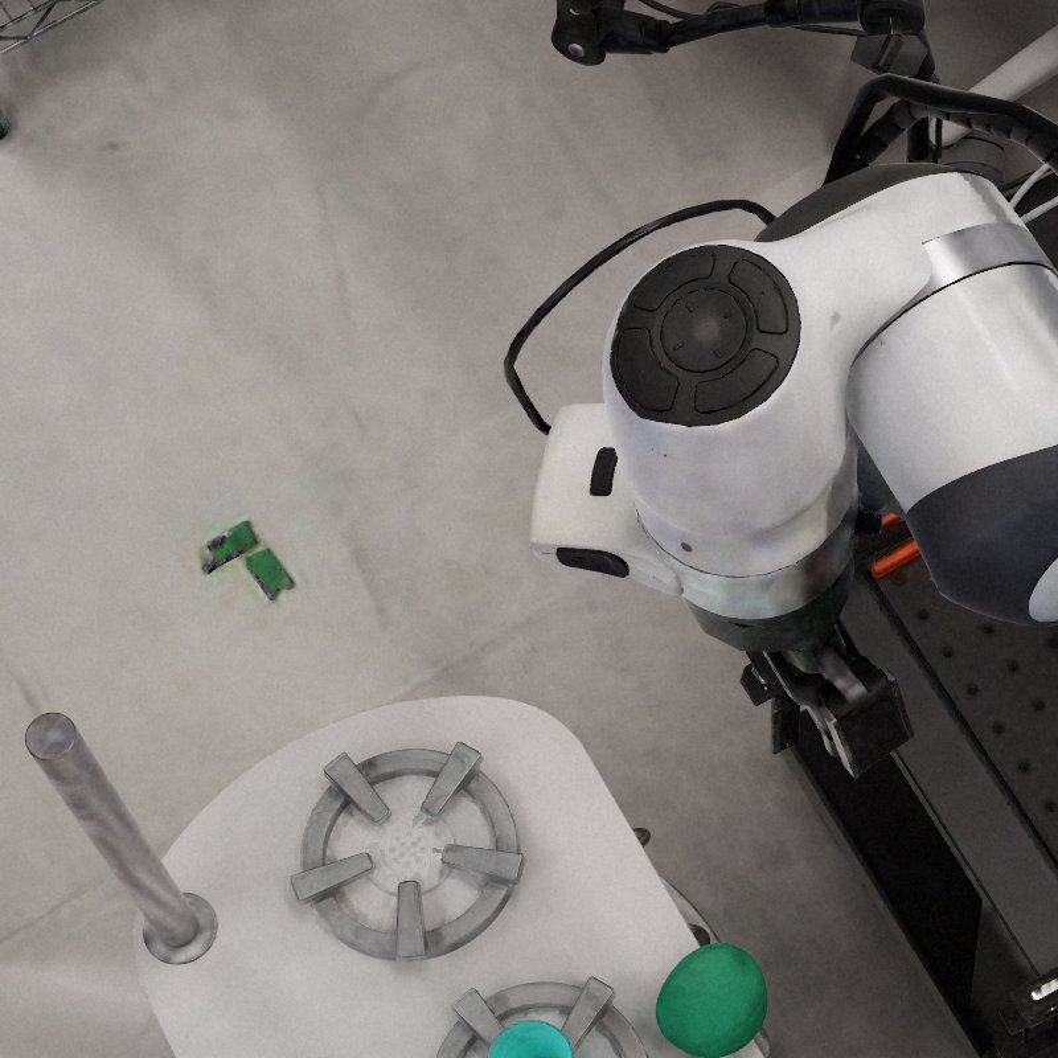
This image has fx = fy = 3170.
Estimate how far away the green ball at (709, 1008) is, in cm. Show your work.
Real span ≈ 6.8 cm
Opposite edges: (688, 1053), (740, 948)
Span in pixels = √((740 - 688)² + (1053 - 948)²) = 117 px
Distance = focal length · real span / span in pixels = 3170 · 6.8 / 117 = 184.2 cm
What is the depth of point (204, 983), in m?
1.90
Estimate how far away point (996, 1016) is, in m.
2.23
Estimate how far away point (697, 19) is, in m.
1.67
